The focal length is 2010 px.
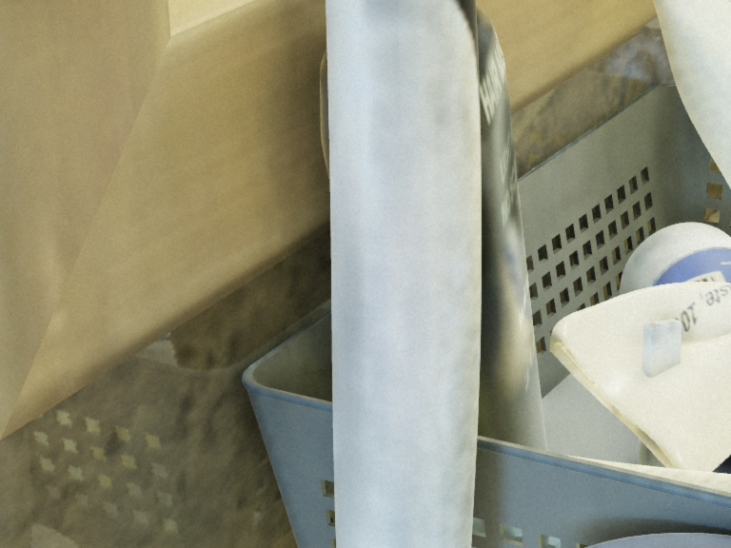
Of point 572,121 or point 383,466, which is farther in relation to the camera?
point 572,121

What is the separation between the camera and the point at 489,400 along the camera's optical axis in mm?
429

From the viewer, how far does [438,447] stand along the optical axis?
0.36m

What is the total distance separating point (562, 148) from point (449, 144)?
8.19 inches

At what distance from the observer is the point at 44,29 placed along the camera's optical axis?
34.6cm

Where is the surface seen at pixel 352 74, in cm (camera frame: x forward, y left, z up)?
(33.4, 0.2, 3.3)

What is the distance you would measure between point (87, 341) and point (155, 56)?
0.06m

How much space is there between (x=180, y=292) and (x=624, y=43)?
21.5 centimetres

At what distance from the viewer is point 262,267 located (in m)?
0.42

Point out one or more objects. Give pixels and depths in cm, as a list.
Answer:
- white cylinder [418,48]: 33.0 cm

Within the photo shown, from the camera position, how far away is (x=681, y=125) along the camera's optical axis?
0.59 m

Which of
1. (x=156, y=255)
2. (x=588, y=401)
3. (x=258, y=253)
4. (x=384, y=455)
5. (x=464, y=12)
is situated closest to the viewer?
(x=464, y=12)

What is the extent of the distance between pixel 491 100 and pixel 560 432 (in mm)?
131

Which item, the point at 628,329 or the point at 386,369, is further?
the point at 628,329

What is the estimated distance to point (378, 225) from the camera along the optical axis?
342 mm

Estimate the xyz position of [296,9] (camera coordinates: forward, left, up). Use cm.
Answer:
(41.6, 1.4, 5.5)

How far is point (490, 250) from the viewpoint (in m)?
0.41

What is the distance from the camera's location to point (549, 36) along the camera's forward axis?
52.3 centimetres
